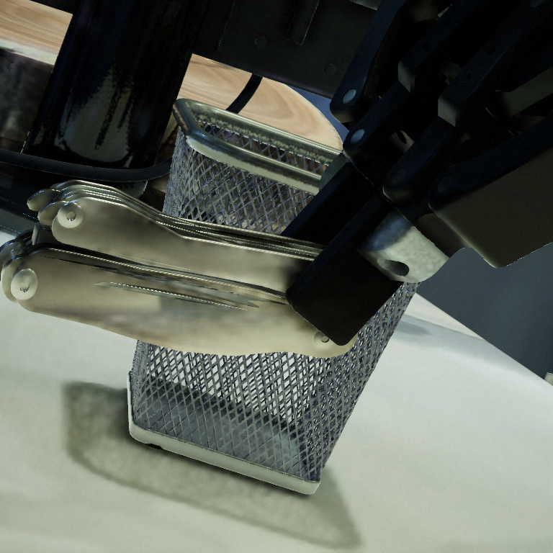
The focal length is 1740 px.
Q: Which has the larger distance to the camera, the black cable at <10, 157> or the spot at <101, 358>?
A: the black cable at <10, 157>
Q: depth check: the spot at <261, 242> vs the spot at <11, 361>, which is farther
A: the spot at <11, 361>
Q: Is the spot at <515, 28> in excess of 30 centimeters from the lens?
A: yes
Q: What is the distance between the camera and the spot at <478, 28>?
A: 46.4 centimeters
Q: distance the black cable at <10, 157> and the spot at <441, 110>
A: 46.3 centimeters
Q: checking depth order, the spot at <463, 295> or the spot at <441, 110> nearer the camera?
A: the spot at <441, 110>
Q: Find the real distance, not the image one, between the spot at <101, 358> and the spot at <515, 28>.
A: 29.5 centimeters
